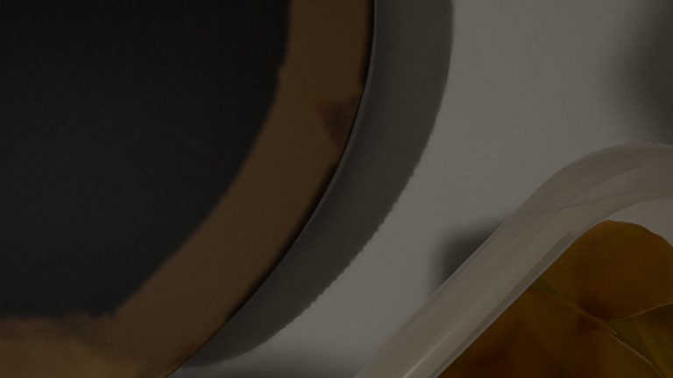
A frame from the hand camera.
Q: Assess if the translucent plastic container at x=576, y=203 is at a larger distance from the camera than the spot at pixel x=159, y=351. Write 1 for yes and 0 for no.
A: 0
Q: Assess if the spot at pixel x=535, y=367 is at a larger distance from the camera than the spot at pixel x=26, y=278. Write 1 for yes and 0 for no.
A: 0
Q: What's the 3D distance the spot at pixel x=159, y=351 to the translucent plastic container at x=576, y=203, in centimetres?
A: 12.0
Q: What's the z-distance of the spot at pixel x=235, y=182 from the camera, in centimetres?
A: 15.6
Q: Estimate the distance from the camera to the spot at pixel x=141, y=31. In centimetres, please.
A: 15.7
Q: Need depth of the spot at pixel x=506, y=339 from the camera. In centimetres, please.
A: 14.2
